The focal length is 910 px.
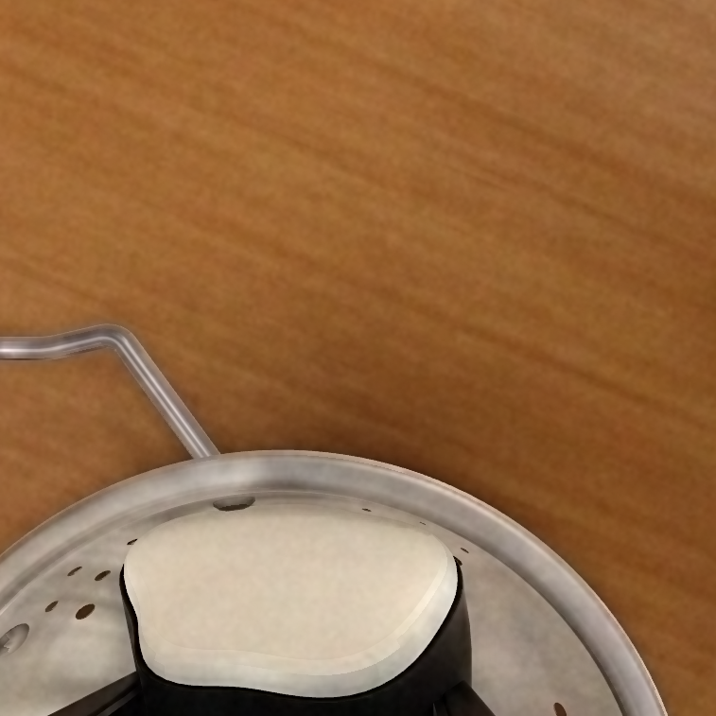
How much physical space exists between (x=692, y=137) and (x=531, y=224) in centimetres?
2.8

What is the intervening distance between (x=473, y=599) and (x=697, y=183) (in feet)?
0.236

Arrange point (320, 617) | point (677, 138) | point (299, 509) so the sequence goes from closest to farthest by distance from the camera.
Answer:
point (320, 617) < point (299, 509) < point (677, 138)

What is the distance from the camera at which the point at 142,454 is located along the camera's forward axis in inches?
5.68

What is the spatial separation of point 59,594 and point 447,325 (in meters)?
0.067

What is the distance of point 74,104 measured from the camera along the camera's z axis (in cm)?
14.2

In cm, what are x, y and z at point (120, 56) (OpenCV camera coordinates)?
(-3.6, -4.6, 14.1)

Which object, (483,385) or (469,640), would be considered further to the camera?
(483,385)

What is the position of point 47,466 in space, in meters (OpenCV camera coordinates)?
(-0.048, 0.017, 0.145)

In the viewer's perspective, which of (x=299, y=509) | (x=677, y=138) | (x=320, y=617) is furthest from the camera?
(x=677, y=138)

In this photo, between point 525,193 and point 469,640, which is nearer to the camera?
point 469,640

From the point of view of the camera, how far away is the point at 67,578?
11.6 centimetres

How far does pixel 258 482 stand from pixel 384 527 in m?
0.016

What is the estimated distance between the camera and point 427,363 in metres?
0.141

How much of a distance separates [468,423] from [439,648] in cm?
5.2

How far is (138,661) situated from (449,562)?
0.114 ft

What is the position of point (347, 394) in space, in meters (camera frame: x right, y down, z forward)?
(-0.002, 0.006, 0.142)

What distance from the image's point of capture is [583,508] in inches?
5.56

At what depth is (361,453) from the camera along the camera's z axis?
143mm

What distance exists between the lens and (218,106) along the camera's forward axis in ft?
0.462

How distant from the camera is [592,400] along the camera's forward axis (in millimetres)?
140

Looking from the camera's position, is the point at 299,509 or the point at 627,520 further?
the point at 627,520

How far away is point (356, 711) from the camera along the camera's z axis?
0.087m
